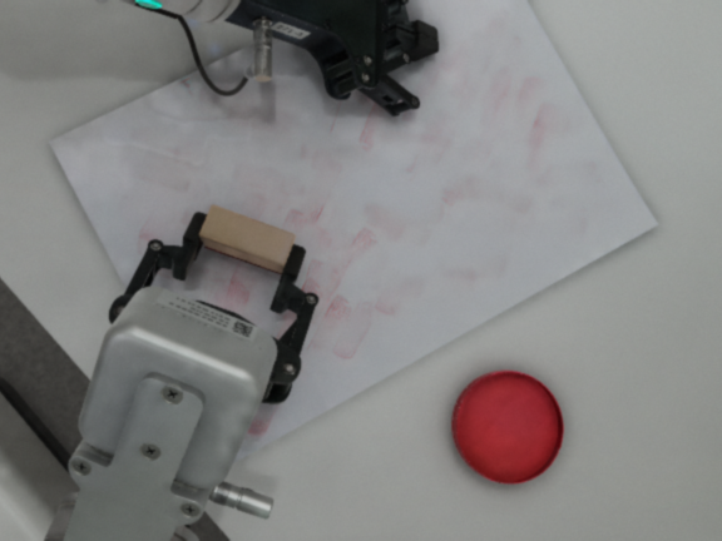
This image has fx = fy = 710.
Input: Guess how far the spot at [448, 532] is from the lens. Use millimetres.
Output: 408 mm
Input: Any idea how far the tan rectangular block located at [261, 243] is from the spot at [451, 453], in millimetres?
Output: 168 mm
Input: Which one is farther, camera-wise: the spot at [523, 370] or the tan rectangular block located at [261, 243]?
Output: the spot at [523, 370]
